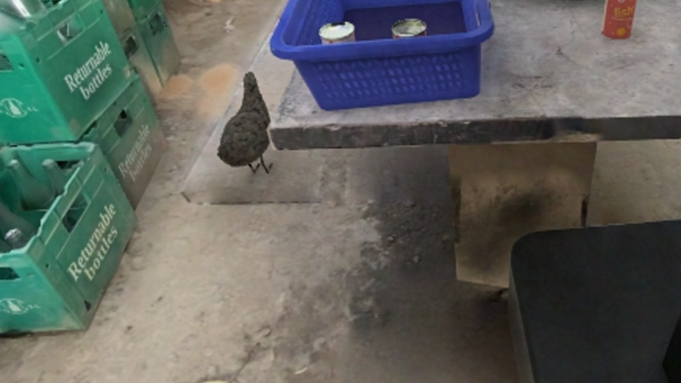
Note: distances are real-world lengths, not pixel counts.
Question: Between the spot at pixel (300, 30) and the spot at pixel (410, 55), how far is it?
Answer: 18.8 cm

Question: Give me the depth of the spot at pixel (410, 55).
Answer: 66.2 cm

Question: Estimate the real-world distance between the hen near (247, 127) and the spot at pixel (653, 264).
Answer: 114.8 cm

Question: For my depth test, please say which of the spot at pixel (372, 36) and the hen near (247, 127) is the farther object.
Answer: The hen near (247, 127)

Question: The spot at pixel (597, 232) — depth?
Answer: 104.3 cm

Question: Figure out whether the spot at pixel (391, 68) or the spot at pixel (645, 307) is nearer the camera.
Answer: The spot at pixel (391, 68)

